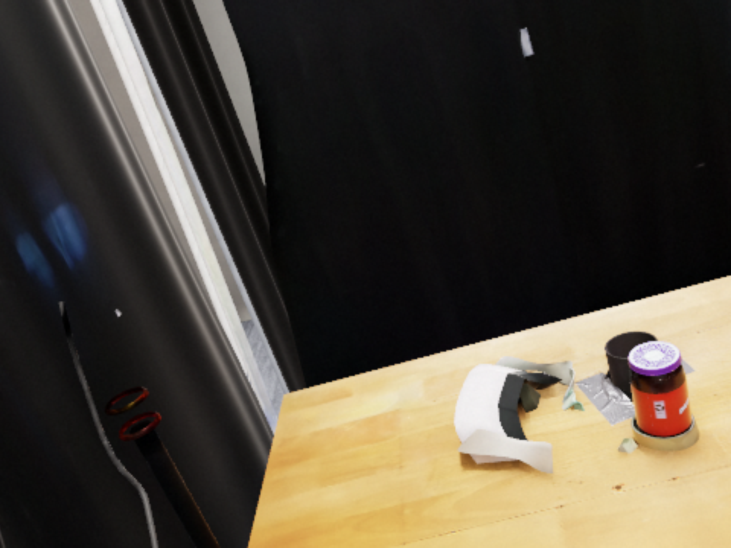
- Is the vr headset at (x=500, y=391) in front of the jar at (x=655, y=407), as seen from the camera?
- No
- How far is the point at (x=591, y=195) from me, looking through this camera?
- 1.48m
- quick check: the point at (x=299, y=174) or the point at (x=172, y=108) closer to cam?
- The point at (x=299, y=174)
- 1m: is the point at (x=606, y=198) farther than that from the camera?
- Yes
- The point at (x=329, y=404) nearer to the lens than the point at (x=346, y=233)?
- Yes
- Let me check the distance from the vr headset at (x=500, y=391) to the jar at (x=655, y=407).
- 0.22m
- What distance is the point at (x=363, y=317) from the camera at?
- 1.58m
